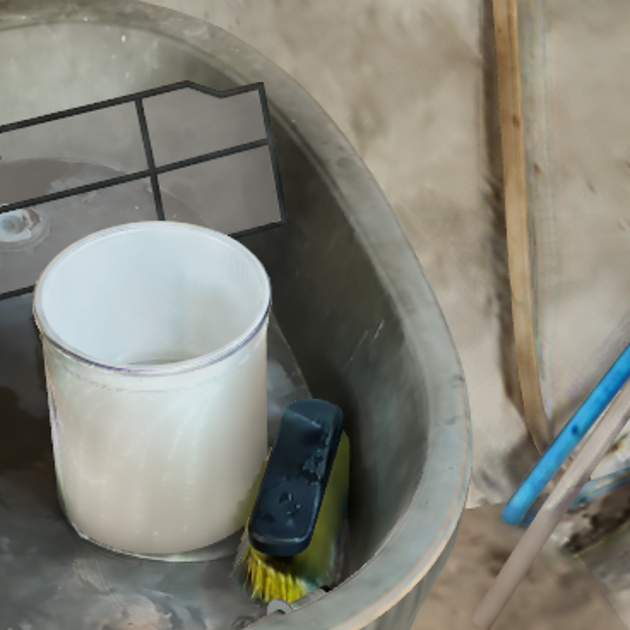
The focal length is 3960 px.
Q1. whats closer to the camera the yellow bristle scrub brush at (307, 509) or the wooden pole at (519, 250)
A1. the yellow bristle scrub brush

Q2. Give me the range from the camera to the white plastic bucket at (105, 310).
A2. ~10.0 ft

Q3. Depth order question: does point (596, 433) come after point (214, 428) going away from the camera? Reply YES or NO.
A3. YES

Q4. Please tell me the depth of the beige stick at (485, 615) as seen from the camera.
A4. ~13.0 ft

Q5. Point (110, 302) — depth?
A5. ~10.0 ft

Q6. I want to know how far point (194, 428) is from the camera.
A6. ~9.7 ft

